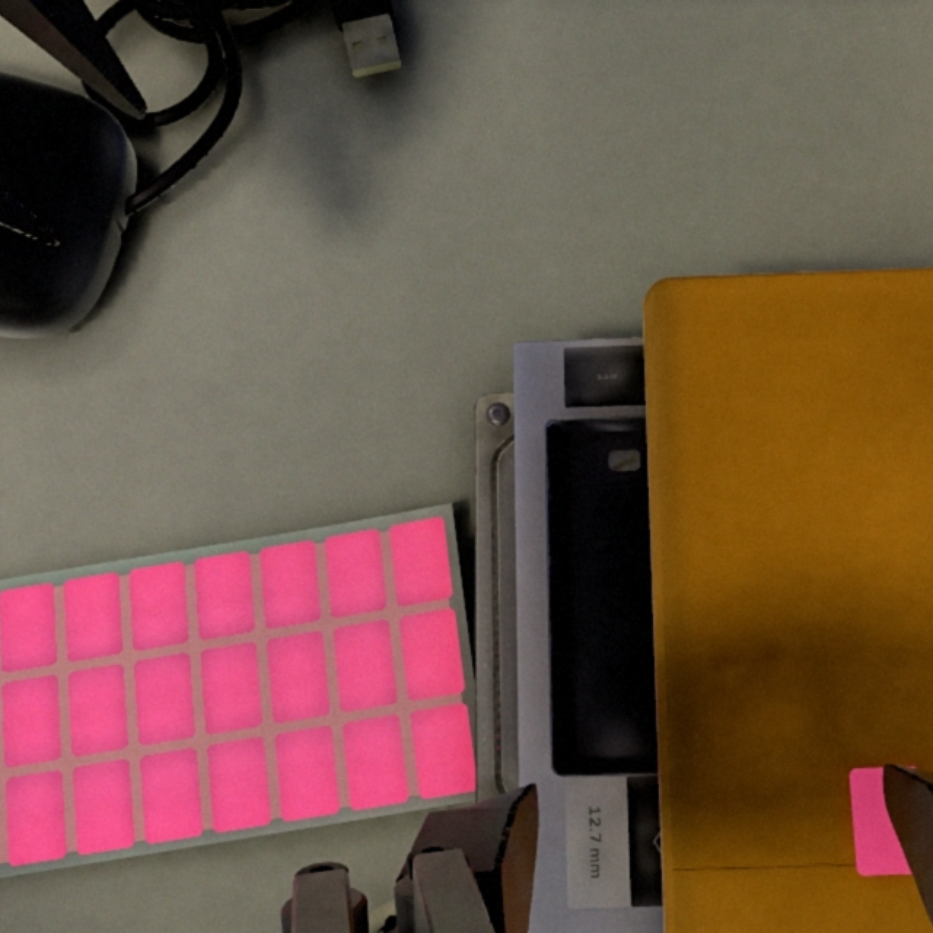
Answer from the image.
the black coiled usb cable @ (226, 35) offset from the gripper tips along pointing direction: 11.3 cm.
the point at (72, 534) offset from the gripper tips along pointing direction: 8.4 cm.
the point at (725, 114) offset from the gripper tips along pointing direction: 11.4 cm.
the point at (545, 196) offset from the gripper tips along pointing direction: 10.8 cm.
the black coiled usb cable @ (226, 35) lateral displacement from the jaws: 11.4 cm left.
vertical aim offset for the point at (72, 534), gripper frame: 3.5 cm up.
